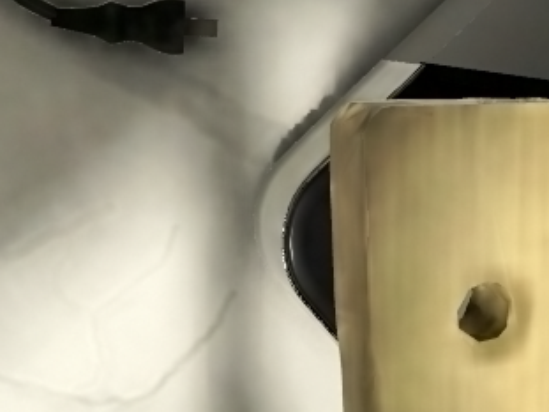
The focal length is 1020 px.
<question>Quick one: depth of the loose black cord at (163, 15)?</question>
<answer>350 mm</answer>
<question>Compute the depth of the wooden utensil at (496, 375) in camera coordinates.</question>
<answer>93 mm</answer>
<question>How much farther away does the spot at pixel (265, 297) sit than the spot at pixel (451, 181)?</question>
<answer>310 mm</answer>
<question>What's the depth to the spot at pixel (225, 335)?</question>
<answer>397 mm</answer>
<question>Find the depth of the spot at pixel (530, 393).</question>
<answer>95 mm</answer>
